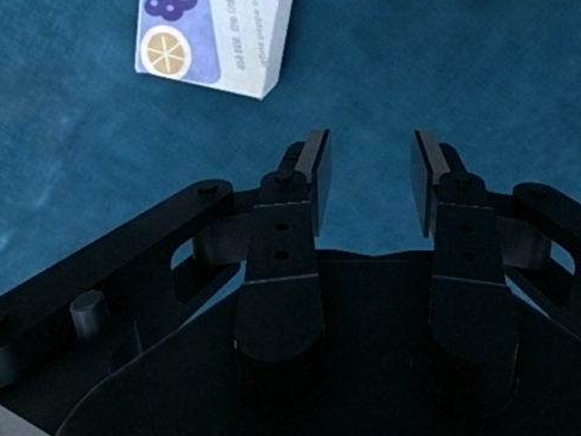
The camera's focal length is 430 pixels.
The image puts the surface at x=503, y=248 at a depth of 0.105 m.
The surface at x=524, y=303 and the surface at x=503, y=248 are 0.036 m apart.
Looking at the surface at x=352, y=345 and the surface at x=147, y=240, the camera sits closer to the surface at x=352, y=345.
